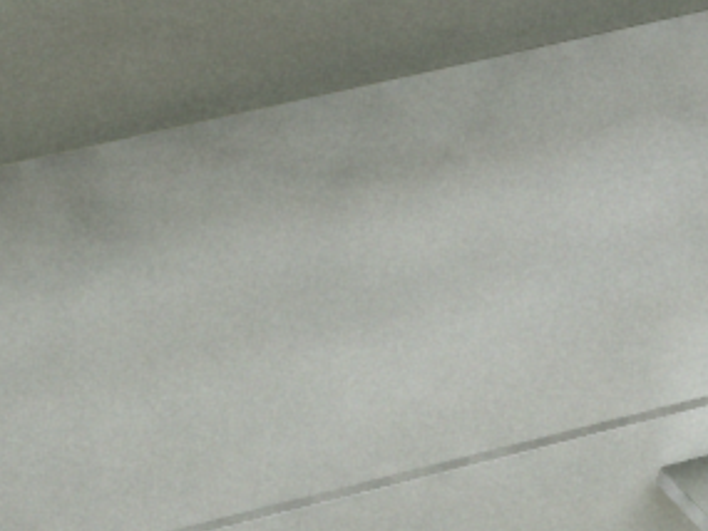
Looking through the camera, the spot at pixel (383, 499) is about 42.5 centimetres away.
The distance from the spot at pixel (490, 341) to the spot at pixel (627, 249) is 3.2 centimetres.
Relative to the camera, the spot at pixel (604, 348) sits at a depth of 38.7 centimetres.
